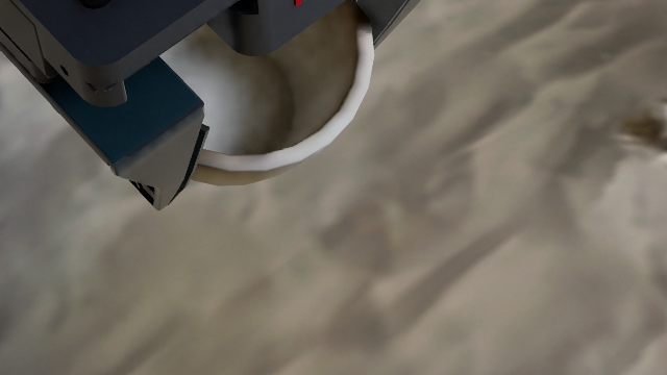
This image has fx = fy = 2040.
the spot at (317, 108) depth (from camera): 45 cm.
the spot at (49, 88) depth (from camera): 37 cm.
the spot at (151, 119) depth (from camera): 36 cm.
